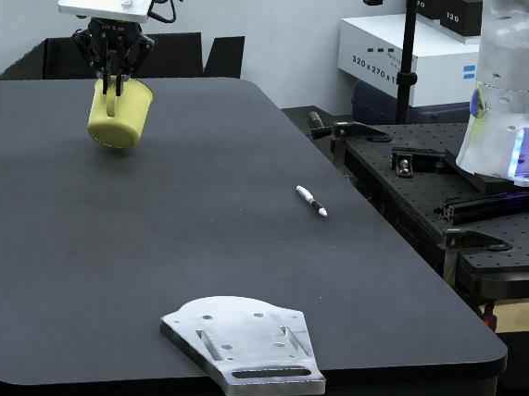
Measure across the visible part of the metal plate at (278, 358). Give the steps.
Actual span ≈ 16.7 cm
Opposite edges: (180, 349), (311, 343)
Apparent span = √((311 - 180)² + (349 - 343)²) = 131 px
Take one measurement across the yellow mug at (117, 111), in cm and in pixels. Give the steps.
Actual span ≈ 8.8 cm
Opposite edges: (91, 107), (146, 116)
Apparent span = √((146 - 91)² + (116 - 107)²) = 56 px
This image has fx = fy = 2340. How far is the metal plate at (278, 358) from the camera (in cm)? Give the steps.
Distance = focal length × actual span / apparent span = 2340 × 16.7 / 131 = 298.3 cm
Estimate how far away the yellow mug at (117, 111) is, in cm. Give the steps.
Distance = focal length × actual span / apparent span = 2340 × 8.8 / 56 = 367.7 cm
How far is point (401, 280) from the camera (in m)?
3.281
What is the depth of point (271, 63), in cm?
517.1
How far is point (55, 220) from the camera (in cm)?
342.6
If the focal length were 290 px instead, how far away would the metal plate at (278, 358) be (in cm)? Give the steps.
Distance = focal length × actual span / apparent span = 290 × 16.7 / 131 = 37.0 cm
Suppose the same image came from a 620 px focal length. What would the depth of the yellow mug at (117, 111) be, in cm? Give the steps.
Distance = focal length × actual span / apparent span = 620 × 8.8 / 56 = 97.4 cm
